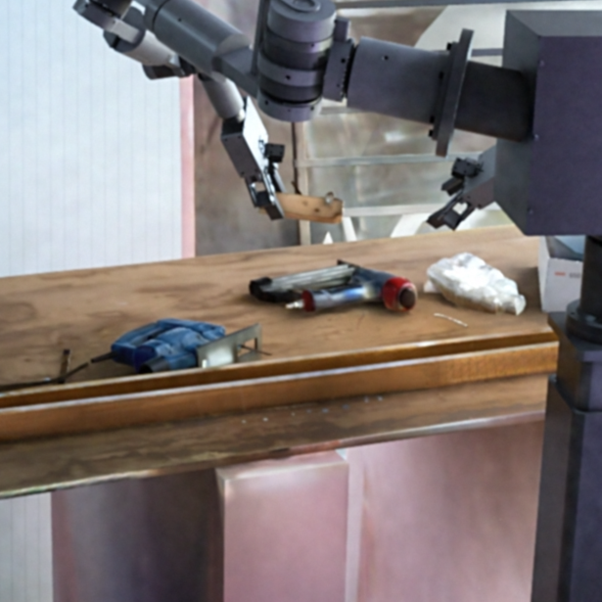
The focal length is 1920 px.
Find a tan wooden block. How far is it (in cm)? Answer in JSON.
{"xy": [312, 209], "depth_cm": 321.1}
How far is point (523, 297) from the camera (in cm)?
336.9
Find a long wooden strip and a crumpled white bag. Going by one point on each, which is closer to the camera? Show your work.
Long wooden strip: at (447, 369), depth ≈ 300.4 cm
Crumpled white bag: at (485, 287), depth ≈ 337.1 cm
Comparison: 300.4 < 337.1
Closer: long wooden strip
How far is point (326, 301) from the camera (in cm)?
329.5
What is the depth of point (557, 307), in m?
3.345
